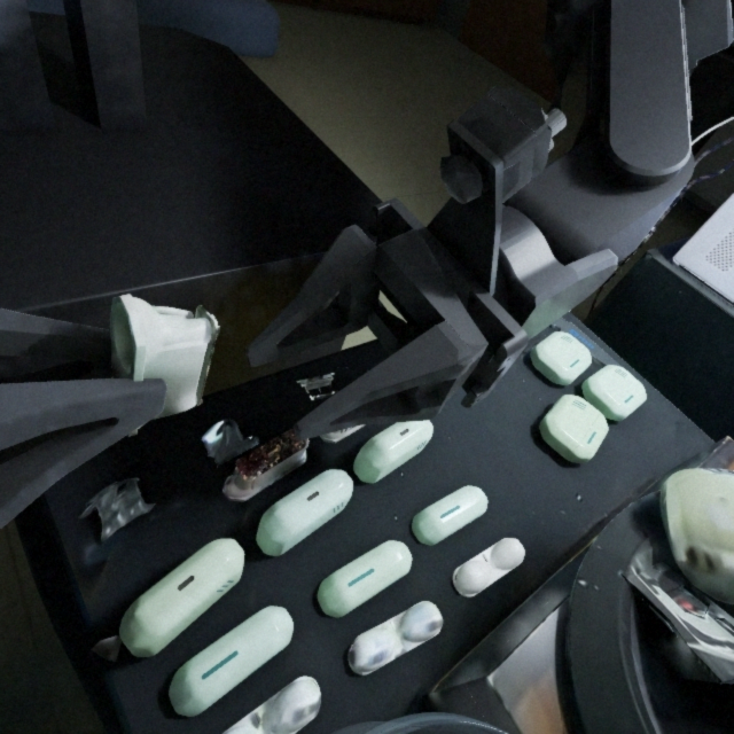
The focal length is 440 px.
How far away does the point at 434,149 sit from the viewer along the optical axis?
1.35 m

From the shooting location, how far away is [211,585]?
0.20 m

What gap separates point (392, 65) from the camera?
1770mm

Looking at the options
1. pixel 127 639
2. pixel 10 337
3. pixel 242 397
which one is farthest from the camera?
pixel 242 397

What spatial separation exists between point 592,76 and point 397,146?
1132 millimetres

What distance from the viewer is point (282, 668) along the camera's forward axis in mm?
214

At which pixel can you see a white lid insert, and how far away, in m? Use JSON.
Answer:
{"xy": [502, 553], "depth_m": 0.274}

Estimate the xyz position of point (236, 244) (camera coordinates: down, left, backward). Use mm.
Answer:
(-123, 131, -447)

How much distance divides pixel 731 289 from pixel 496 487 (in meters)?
0.31

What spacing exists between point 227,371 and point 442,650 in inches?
15.53

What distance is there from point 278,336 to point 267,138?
1.656 ft

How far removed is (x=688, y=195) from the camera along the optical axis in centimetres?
145.8

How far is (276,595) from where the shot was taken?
23.3 centimetres

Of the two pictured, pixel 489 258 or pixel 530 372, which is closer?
pixel 489 258

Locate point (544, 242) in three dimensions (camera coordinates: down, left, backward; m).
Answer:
(-0.061, -0.087, -0.218)

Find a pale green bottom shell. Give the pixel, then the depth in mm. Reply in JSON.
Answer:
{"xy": [217, 561], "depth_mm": 208}

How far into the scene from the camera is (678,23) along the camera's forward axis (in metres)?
0.26

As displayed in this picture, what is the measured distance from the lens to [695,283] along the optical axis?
0.42 meters

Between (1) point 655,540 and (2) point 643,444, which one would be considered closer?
(1) point 655,540

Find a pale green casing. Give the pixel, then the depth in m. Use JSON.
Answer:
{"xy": [202, 680], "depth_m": 0.191}
